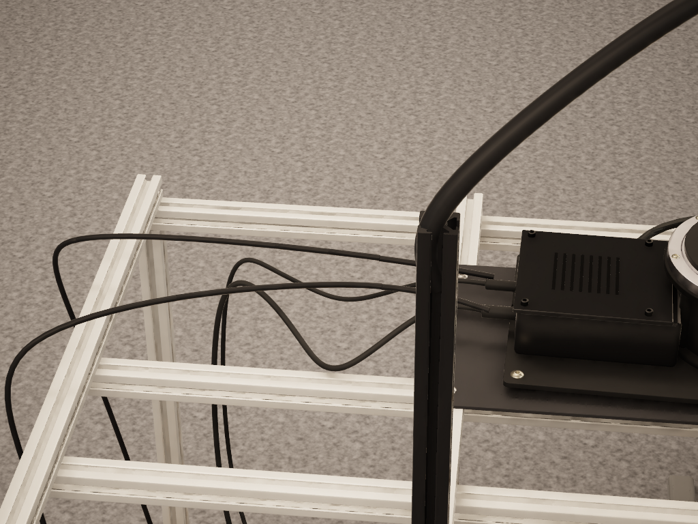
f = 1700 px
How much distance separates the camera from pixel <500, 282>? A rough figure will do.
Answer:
1.2 m
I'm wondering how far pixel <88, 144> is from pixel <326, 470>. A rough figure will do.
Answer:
0.8 m
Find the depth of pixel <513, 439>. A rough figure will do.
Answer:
2.1 m
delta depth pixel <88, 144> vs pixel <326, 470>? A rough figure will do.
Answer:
0.6 m
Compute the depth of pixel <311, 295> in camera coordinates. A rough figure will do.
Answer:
2.3 m
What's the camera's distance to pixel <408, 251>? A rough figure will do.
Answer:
2.4 m
